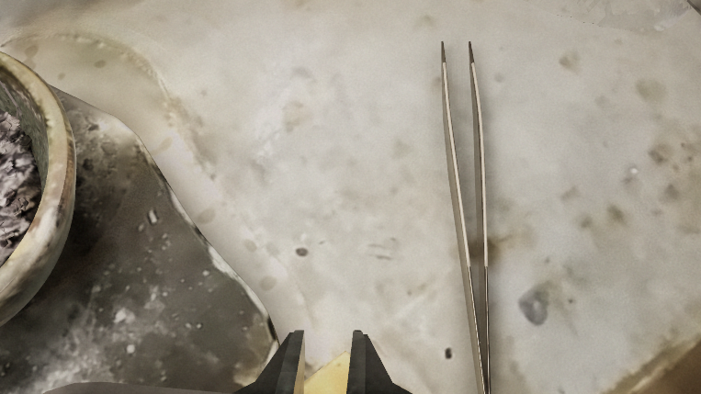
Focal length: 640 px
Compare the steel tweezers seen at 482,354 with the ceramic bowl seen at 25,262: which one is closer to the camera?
The ceramic bowl

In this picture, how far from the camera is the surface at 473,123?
0.26 m

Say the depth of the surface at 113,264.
0.21 m

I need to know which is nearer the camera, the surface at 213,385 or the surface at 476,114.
The surface at 213,385

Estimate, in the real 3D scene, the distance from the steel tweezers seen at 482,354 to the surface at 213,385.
0.09 m

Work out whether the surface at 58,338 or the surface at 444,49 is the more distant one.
The surface at 444,49

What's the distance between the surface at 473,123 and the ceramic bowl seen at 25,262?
0.17 m

